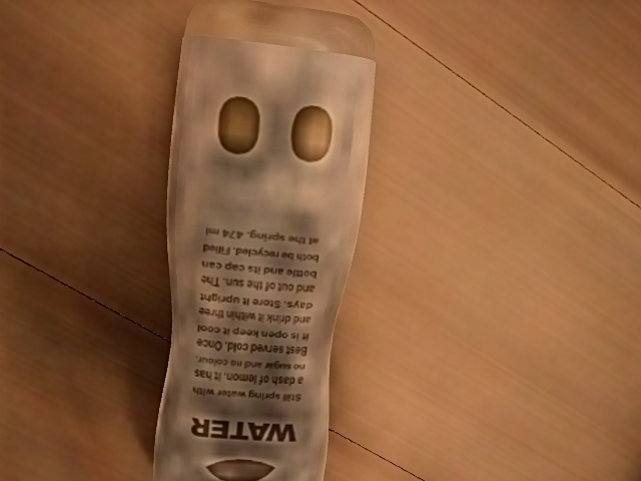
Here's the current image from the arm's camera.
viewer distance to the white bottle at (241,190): 15.5 centimeters
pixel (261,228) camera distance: 15.8 centimeters
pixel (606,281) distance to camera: 23.2 centimeters
